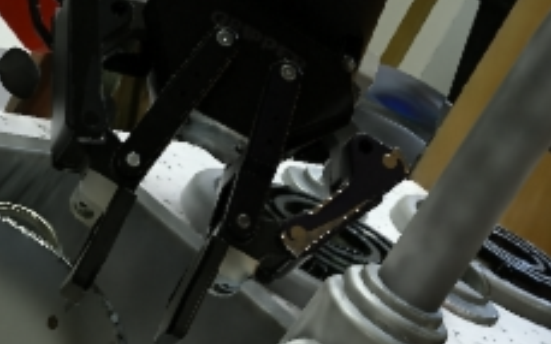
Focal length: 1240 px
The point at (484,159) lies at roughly 12.3 inches from the camera.
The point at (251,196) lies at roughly 16.4 inches from the camera.
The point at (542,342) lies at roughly 26.1 inches from the camera.
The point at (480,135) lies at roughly 12.4 inches from the camera.
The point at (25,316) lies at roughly 17.9 inches from the camera.
